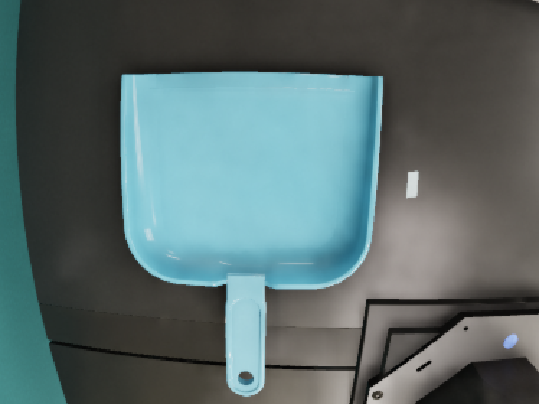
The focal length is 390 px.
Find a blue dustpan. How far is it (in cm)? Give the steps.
Pixel: (299, 147)
Edge pixels: (125, 234), (371, 234)
Size in the image = 371 - 125 = 246 px
Actual size ≈ 14.6 cm
Depth = focal length * actual size / size in the image = 390 * 14.6 / 246 = 23.1 cm
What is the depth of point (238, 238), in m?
0.239
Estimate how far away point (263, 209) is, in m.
0.234
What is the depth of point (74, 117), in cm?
22.6
